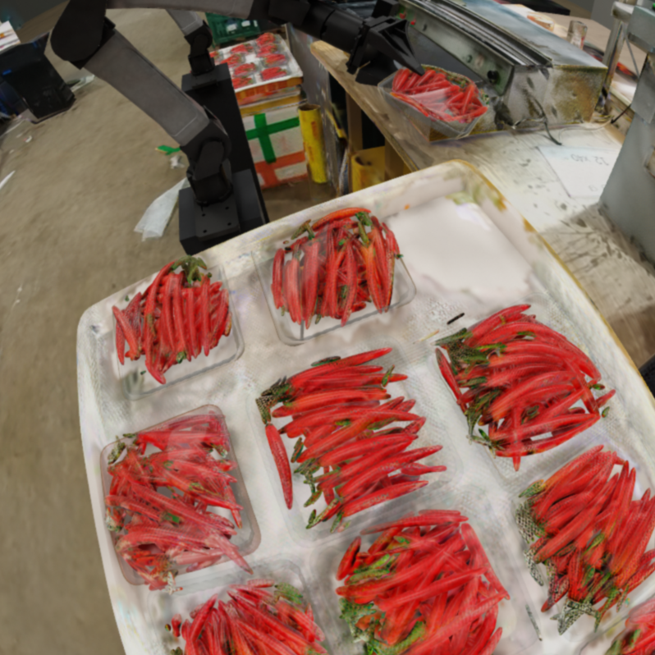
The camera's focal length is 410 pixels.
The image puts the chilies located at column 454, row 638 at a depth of 20 centimeters.
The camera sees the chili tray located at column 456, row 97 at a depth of 42 centimeters.
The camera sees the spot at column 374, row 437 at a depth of 27 centimeters.
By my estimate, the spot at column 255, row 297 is 38 centimeters from the camera.
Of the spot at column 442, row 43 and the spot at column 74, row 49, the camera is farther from the spot at column 442, row 43.
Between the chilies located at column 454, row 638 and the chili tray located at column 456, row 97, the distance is 52 centimeters.
